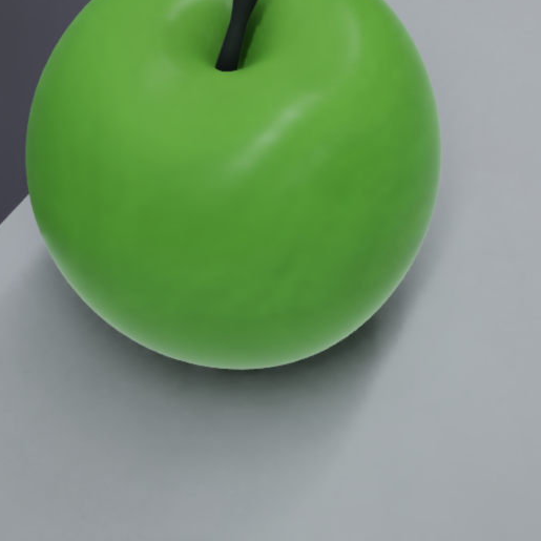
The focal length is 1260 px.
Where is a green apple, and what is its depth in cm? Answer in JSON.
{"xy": [267, 155], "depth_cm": 20.7}
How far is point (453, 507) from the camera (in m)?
0.236
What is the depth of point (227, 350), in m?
0.228
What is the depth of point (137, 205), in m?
0.211
